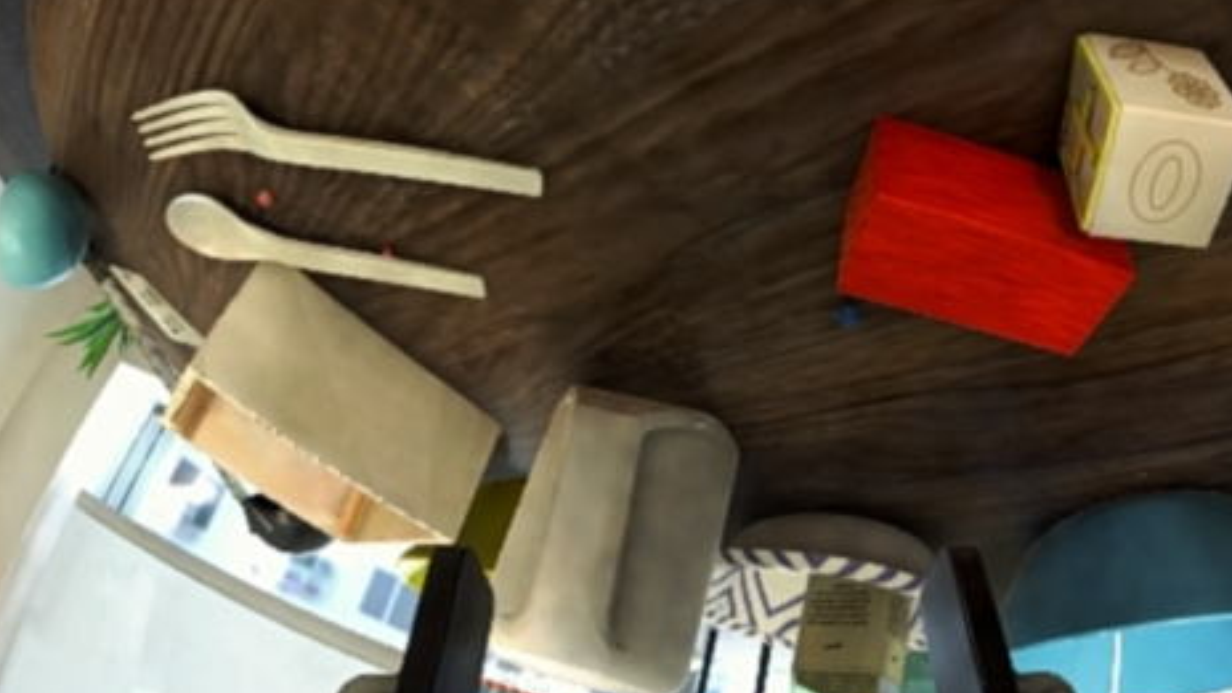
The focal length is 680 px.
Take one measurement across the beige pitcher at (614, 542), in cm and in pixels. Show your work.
Physical size ~ 7.4 cm
Opposite edges: (513, 519), (713, 566)
Size in pixels = sqrt((713 - 513)**2 + (566 - 519)**2) = 205 px
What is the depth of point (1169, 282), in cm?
15.4
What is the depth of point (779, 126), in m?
0.15
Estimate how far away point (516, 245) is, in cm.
20.3
